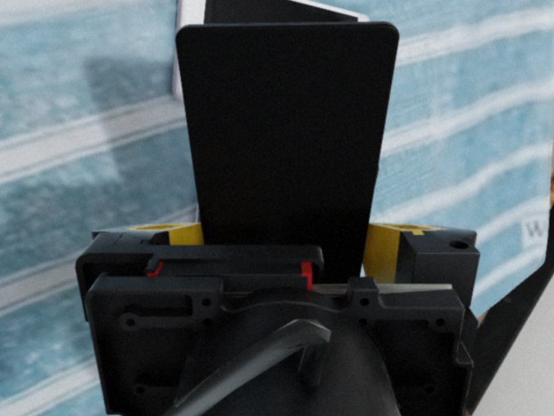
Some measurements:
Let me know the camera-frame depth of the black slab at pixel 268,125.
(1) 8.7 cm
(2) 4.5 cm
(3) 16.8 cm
3
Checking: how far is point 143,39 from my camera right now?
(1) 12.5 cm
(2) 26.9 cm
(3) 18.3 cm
2
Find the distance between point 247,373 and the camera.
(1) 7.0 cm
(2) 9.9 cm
1
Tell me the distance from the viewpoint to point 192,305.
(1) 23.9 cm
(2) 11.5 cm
2
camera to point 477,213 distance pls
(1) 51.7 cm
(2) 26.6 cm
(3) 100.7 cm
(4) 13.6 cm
1
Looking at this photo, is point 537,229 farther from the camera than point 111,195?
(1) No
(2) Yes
2
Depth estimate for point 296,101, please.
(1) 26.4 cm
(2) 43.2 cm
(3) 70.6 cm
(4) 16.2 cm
4
